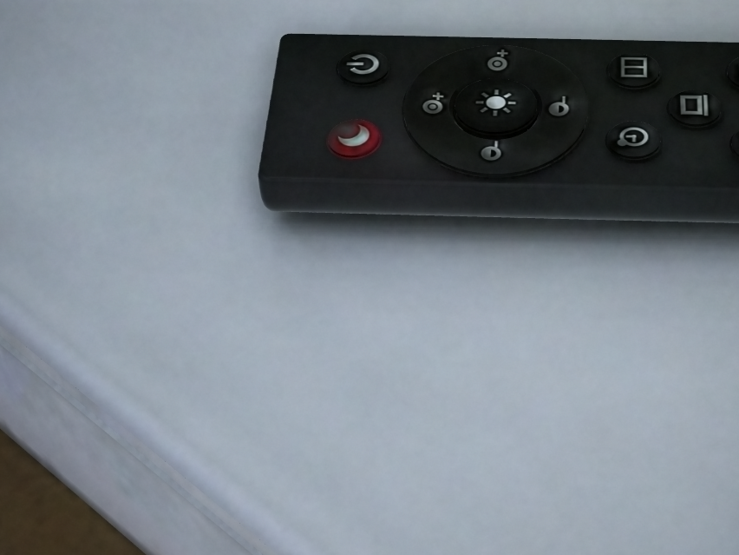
[request] I'd like the distance from the camera to the black remote control at 391,115. (in inches) Reply in plain English.
[reply] 16.8 inches, roughly.
[request] how far the surface at 553,439 from the black remote control at 391,115
(in inches) Reply in plain English.
[reply] roughly 2.7 inches
[request] Need depth of the surface at 553,439 from the camera. (in inches) Reply in plain English.
[reply] Its depth is about 15.4 inches.
[request] Give an estimate of the distance between the surface at 588,134 and the surface at 378,56. (in inches) Reply in plain English.
[reply] roughly 1.6 inches
[request] Is the surface at 436,409 nearer than 30 inches to the camera or not? Return a boolean.
[reply] True
[request] If I'm looking through this camera, how far away is the surface at 378,56 in inches? Reply in plain English.
[reply] About 17.2 inches.
